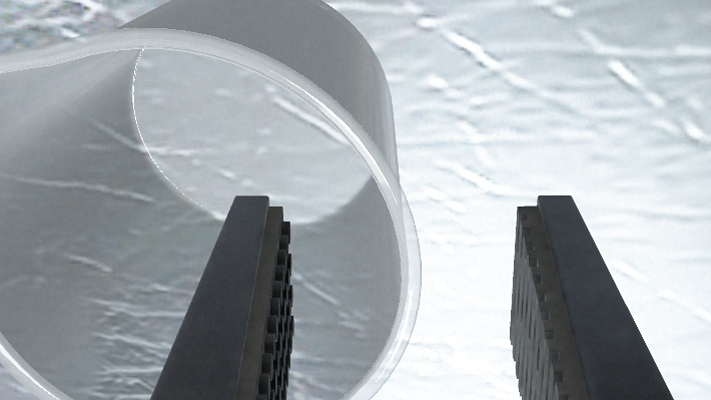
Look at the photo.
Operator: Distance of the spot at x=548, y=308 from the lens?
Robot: Its depth is about 5.7 inches.
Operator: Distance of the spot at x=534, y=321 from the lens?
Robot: Its depth is about 5.9 inches.
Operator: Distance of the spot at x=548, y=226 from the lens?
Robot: Its depth is about 6.4 inches.
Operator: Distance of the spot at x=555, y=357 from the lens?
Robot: Its depth is about 5.4 inches.
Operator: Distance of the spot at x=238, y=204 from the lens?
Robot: Its depth is about 6.6 inches.
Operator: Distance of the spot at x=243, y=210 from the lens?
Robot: Its depth is about 6.5 inches.
